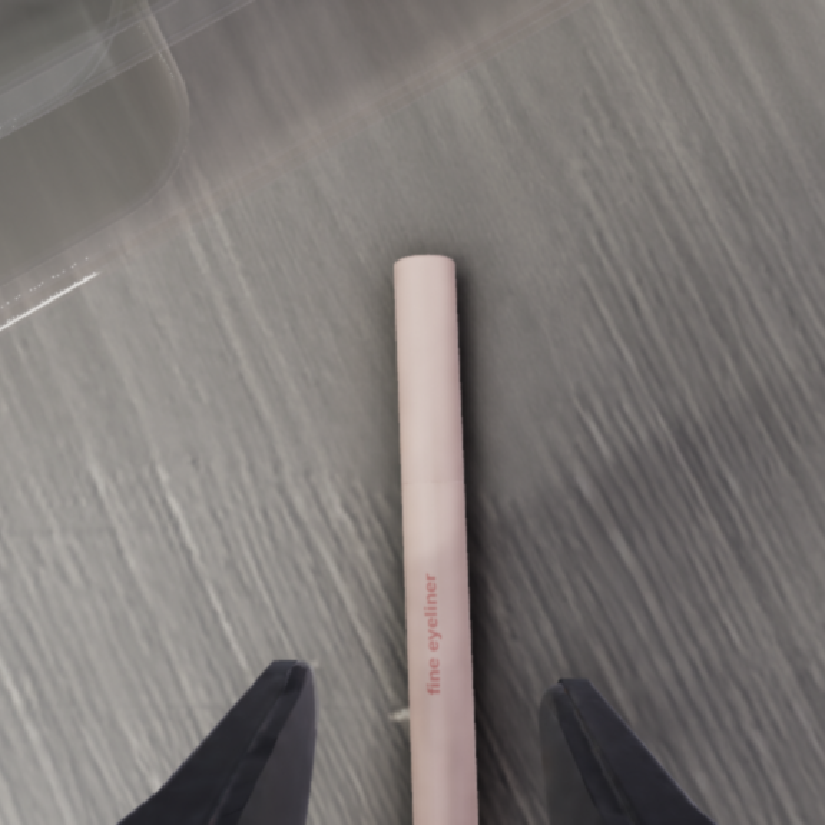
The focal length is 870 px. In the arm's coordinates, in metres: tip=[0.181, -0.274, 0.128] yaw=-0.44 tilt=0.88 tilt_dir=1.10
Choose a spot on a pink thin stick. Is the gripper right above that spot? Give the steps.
Pink thin stick: pixel (434, 771)
Where the gripper would land: (421, 617)
Error right in the picture ≈ 0.003 m
Error up in the picture ≈ -0.027 m
Picture right, in the arm's axes = (cos(yaw), sin(yaw)) = (cos(-0.44), sin(-0.44)) = (0.905, -0.426)
Picture up, in the arm's axes = (-sin(yaw), cos(yaw)) = (0.426, 0.905)
Move = error right × picture right + error up × picture up = 0.003 × (0.905, -0.426) + (-0.027) × (0.426, 0.905) = (-0.009, -0.026) m
Target = tip + move = (0.181, -0.274) + (-0.009, -0.026) = (0.172, -0.300) m
Distance to move = √((-0.009)² + (-0.026)²) = 0.028 m
Lined up (within 0.02 m)? 0.028 ≥ 0.02, so no
